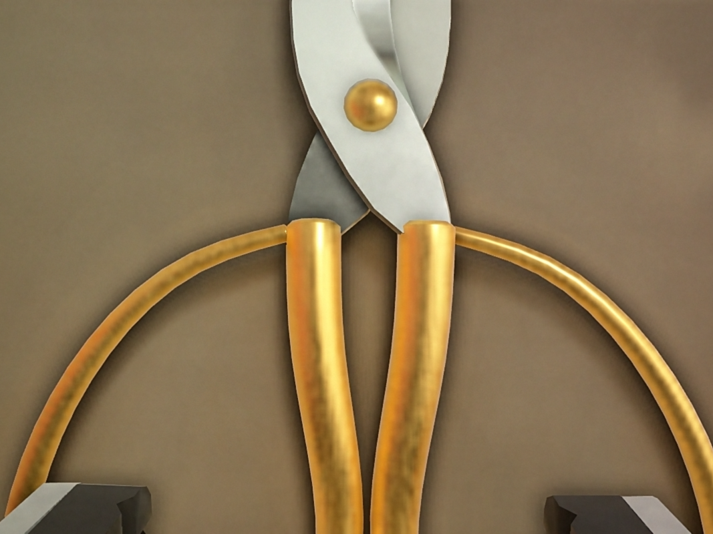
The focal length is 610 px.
Q: distance between the surface at (444, 283) and the gold handled scissors at (351, 169)? Tell me briefly.
Approximately 1 inch.
How far back from the lens is the surface at (655, 518)? Tell me briefly.
Its depth is about 3 inches.
Judge whether the surface at (110, 148) lies more than 3 inches away from the camera. (yes/no)
yes
At what distance from the camera does the gold handled scissors at (351, 169) appear? Tell me briefly.
Estimated at 4 inches.
Tell me the distance between the camera and the surface at (528, 125). Tell me briefly.
The camera is 4 inches from the surface at (528, 125).
Taking 1.8 inches as the threshold, is the surface at (164, 99) beyond it from the camera? (yes/no)
yes
Distance of the surface at (673, 243) from camera < 2.9 inches? (yes/no)
no
The surface at (340, 343) — depth? Tell me briefly.
Roughly 4 inches from the viewpoint.
